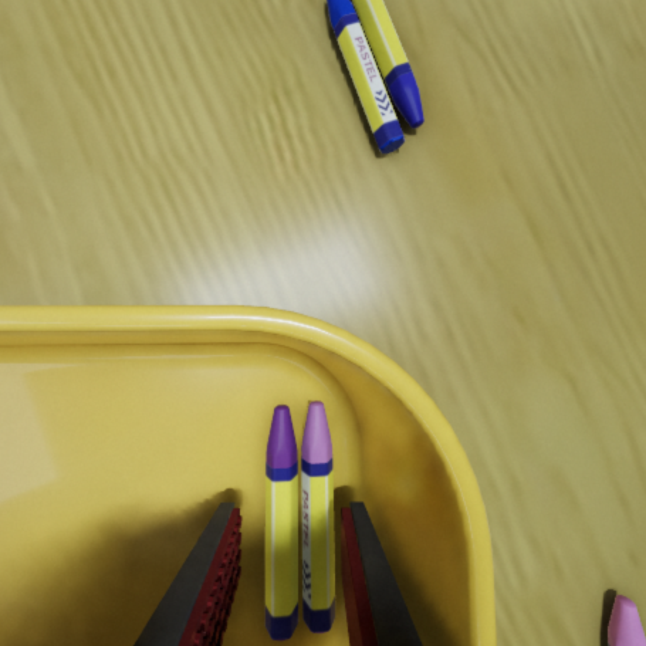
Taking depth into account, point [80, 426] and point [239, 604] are 87 millimeters apart.
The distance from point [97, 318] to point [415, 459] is 73 millimeters.
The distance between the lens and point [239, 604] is 118 millimeters.
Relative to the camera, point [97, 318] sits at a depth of 51 millimeters.
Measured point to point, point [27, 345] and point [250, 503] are 97 millimeters apart.
